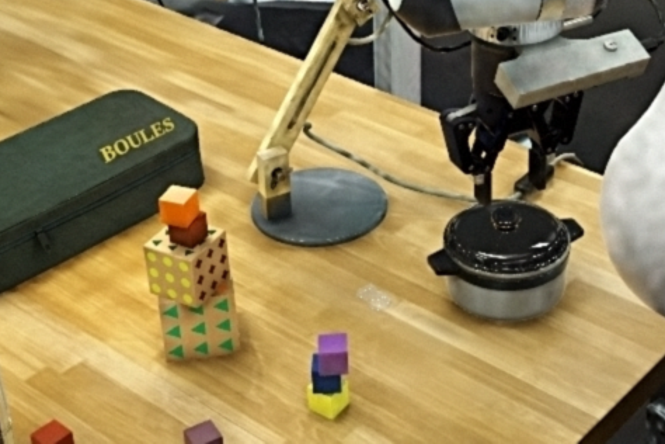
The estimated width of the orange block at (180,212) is 0.04 metres.
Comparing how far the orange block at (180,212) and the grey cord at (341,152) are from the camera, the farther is the grey cord.
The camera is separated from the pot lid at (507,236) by 1.28 metres.
